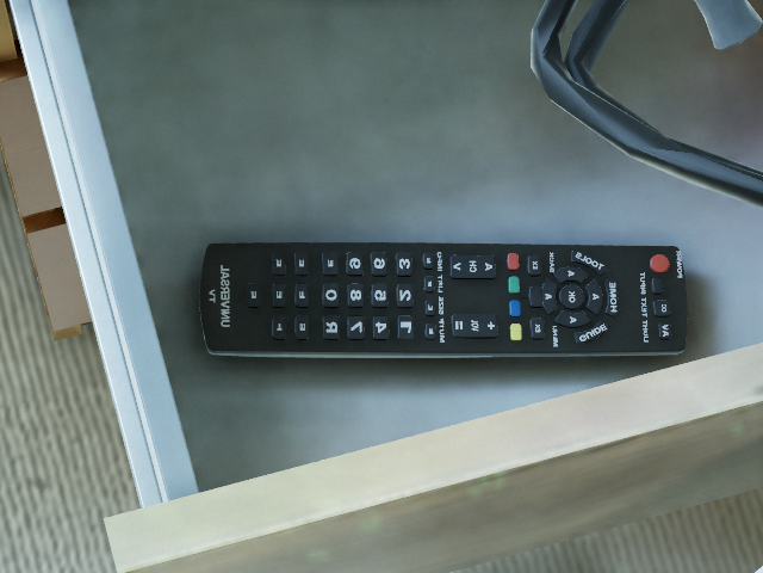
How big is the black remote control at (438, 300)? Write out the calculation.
Real size ~ 20.9 cm
Endpoints: (199, 300), (686, 300)
Size in pixels = 686 - 199 = 487 px
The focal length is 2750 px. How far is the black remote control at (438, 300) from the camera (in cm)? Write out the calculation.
Distance from the camera = focal length * real size / size in pixels = 2750 * 20.9 / 487 = 118.0 cm
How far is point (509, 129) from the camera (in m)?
1.219
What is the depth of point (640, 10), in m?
1.238
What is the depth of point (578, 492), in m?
1.072
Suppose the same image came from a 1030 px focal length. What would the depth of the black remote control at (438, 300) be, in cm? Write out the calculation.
Distance from the camera = focal length * real size / size in pixels = 1030 * 20.9 / 487 = 44.2 cm
